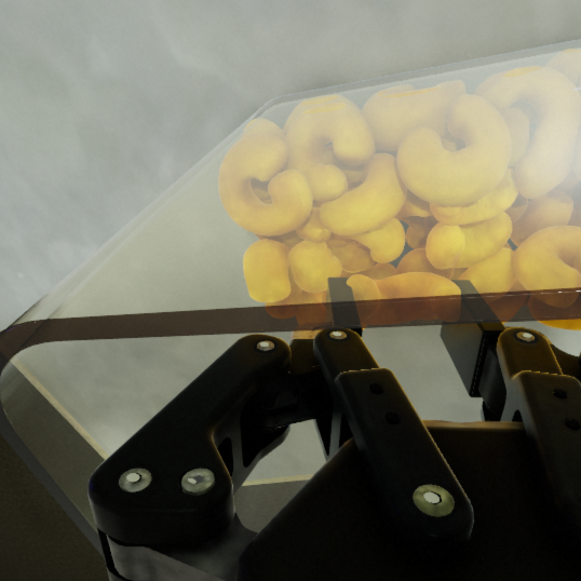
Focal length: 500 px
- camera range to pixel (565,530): 0.070 m
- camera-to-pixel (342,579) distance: 0.066 m
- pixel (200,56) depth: 0.195 m
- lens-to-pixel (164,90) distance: 0.205 m
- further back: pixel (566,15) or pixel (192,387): pixel (566,15)
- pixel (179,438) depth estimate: 0.089 m
